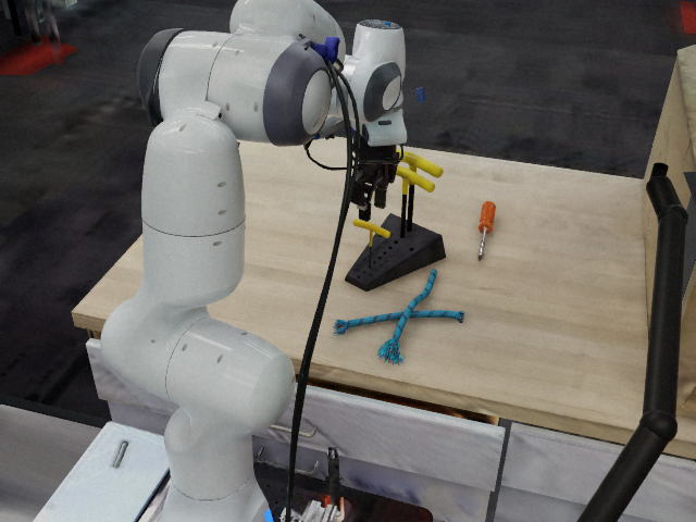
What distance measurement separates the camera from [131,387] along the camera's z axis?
1478 millimetres

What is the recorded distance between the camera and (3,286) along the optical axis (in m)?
2.899

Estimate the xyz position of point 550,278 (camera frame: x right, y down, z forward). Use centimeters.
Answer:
(39.4, 3.5, 153.5)

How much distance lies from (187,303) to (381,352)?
1.782 feet

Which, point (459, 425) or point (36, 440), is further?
point (36, 440)

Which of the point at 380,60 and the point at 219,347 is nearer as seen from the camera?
the point at 219,347

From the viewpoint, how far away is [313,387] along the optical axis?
1.357 metres

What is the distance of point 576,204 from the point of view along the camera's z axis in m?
1.760

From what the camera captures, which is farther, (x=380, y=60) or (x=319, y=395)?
(x=319, y=395)

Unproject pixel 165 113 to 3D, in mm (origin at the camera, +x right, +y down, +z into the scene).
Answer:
(-193, -156, 837)

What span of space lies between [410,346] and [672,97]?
0.769 meters

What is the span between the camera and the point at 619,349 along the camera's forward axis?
4.495 feet

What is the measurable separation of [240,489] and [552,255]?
2.797 ft

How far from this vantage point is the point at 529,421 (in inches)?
50.06

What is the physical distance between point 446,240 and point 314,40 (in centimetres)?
79.5

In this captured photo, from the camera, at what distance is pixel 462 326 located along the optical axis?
4.646 feet

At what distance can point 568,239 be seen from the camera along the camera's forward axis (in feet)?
5.403
